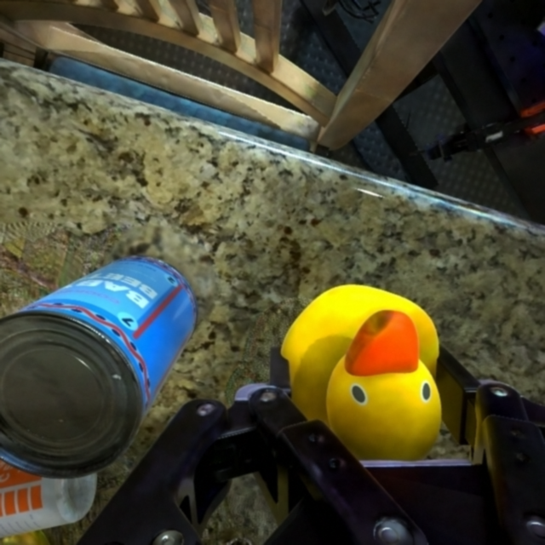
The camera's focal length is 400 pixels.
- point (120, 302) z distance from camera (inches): 7.2
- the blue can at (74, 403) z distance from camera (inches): 6.5
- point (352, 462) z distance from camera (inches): 3.3
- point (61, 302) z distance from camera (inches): 6.5
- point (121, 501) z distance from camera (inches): 3.2
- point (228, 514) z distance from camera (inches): 12.0
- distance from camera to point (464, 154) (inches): 44.9
